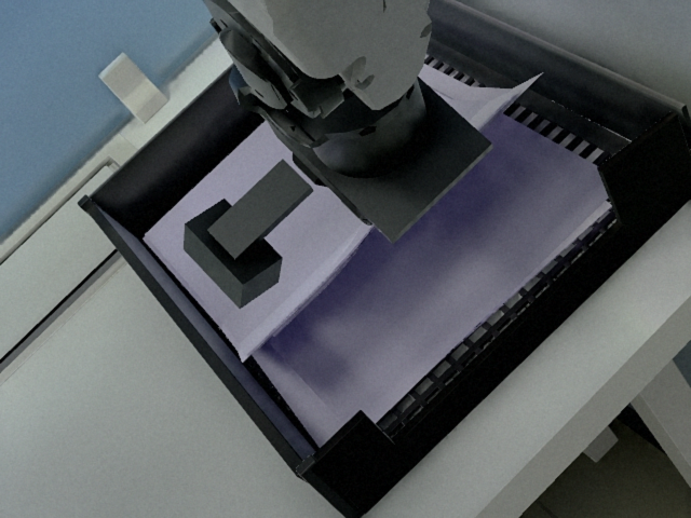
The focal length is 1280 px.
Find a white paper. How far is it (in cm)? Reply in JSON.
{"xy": [316, 422], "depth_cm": 74.1}
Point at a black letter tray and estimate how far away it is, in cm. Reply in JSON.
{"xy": [644, 174], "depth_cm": 67.5}
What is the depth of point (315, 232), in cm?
83.0
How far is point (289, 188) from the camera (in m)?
0.587
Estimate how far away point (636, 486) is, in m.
1.513
